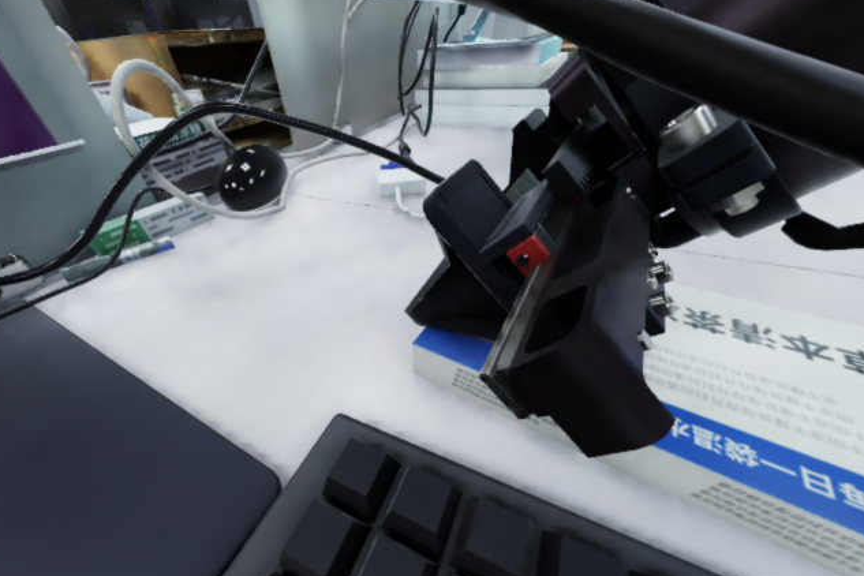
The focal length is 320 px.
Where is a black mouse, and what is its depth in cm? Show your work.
Position in the image: (257, 183)
Edge pixels: (237, 149), (265, 205)
Size in the image = √((265 − 237)² + (205 − 149)²) = 63 px
Physical size ≈ 6.4 cm
Depth = focal length × physical size ÷ size in the image = 320 × 6.4 ÷ 63 = 32.5 cm
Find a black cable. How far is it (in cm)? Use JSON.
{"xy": [356, 142], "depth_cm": 22.0}
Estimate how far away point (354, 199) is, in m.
0.32
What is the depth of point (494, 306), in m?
0.11
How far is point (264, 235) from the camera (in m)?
0.27
